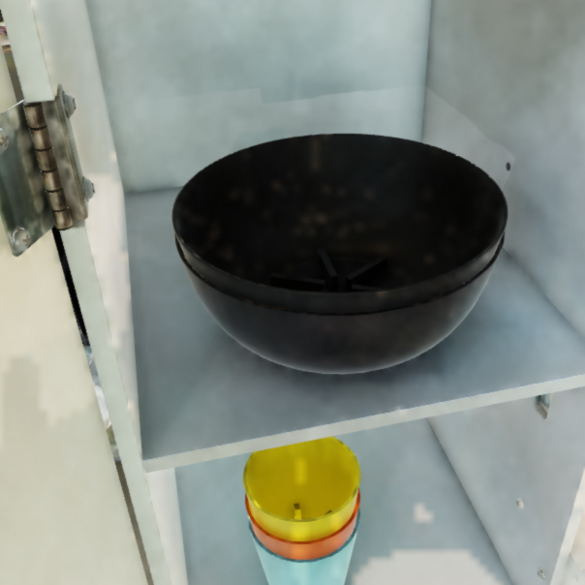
Between the blue cup located at (325, 582) and the black bowl located at (434, 319), the distance is 0.250 m.
Ranking the surface at (546, 427) and the surface at (36, 509) by depth, the farther comes out as the surface at (546, 427).
The segment joining the surface at (149, 474) and the orange cup located at (330, 546) has a length of 0.159 m.
Taking depth into account, the surface at (546, 427) and the surface at (401, 84) are 0.273 m apart.
The picture puts the black bowl located at (434, 319) at a depth of 0.322 m.
Between the surface at (149, 474) and the blue cup located at (325, 582), the object deeper in the scene is the blue cup located at (325, 582).
Checking the surface at (217, 473) against the orange cup located at (330, 546), the one with less depth is the orange cup located at (330, 546).
The distance between the lens and the surface at (375, 445) is 0.650 m.
